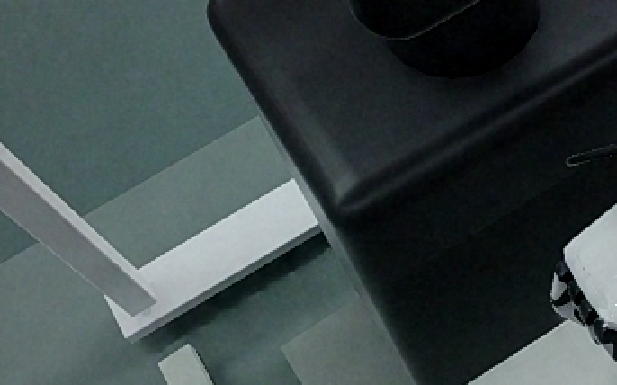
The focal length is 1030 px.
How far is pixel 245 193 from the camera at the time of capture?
1.890 m

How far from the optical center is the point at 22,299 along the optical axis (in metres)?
1.901

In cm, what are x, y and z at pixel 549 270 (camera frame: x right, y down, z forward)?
(28.7, 9.3, 120.4)

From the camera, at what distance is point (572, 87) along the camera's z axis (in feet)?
2.897

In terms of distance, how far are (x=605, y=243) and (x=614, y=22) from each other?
12.56 inches

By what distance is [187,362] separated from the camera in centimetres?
166.4

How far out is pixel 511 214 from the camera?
1018 mm

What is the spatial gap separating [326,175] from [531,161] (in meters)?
0.197

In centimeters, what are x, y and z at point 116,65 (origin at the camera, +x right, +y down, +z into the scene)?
(-36.8, -24.4, 208.0)

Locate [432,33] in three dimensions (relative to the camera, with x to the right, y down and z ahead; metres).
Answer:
(0.102, -0.130, 0.846)

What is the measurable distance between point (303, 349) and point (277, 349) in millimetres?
87

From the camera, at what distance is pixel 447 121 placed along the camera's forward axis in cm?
88.4

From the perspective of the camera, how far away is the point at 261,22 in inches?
38.33

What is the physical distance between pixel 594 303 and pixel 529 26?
1.096ft

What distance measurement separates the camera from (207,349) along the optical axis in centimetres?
177.5

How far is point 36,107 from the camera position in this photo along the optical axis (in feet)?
6.824
